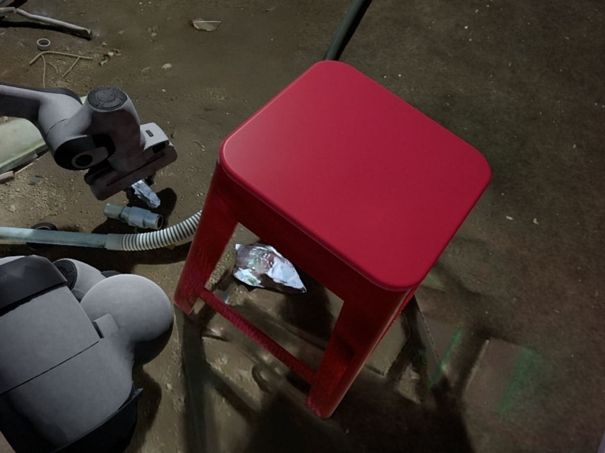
**Question:** Determine whether the red plastic stool seen at (396, 214) is positioned at a distance of less than 200 centimetres from the camera. Answer yes or no.
**Answer:** Yes.

**Question:** What is the depth value of the pale valve fitting seen at (132, 217)? Report lengths in centimetres. Roughly is fine. Don't use digits.
**Answer:** One hundred twenty-four centimetres.

**Question:** how far away is the spot at pixel (361, 328) from the camera in this shot
Report lengths in centimetres. Roughly is fine. Don't use digits.
**Answer:** Eighty-three centimetres.

**Question:** distance camera the spot at pixel (142, 243)
Report lengths in centimetres. Roughly is fine. Don't use digits.
**Answer:** One hundred twenty centimetres.

**Question:** I want to know how far the pale valve fitting seen at (132, 217) is from the spot at pixel (361, 328). Report lengths in centimetres. Roughly is fine. Don't use digits.
**Answer:** Sixty-five centimetres.

**Question:** The plastic pipe seen at (72, 239) is less than 58 centimetres from camera, true? Answer yes or no.
**Answer:** No.

**Question:** how far between the crumpled silver foil seen at (264, 262) and the plastic pipe seen at (72, 239)
Report lengths in centimetres. Roughly is fine. Don't use digits.
**Answer:** Forty-two centimetres.

